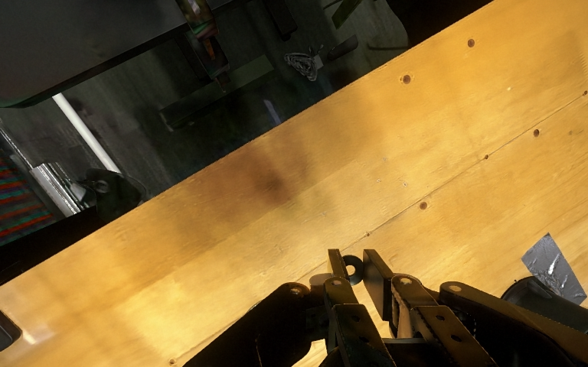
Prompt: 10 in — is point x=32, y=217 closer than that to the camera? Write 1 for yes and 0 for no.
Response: 0

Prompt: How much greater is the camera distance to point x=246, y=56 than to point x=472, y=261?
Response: roughly 28.6 in

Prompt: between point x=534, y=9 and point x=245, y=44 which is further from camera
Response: point x=245, y=44

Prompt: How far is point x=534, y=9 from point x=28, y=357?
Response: roughly 23.3 in

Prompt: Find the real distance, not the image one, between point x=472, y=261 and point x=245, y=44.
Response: roughly 40.8 in

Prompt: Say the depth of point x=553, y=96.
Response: roughly 11.7 in

